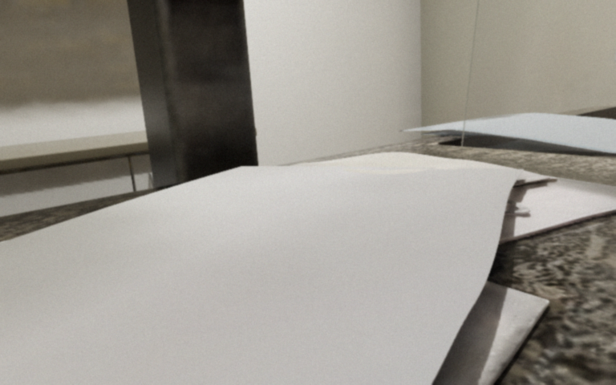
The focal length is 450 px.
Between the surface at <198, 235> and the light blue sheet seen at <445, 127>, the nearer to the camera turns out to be the surface at <198, 235>.
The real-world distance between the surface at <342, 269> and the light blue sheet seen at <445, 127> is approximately 609 mm.
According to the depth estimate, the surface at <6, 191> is 1151 mm from the camera.
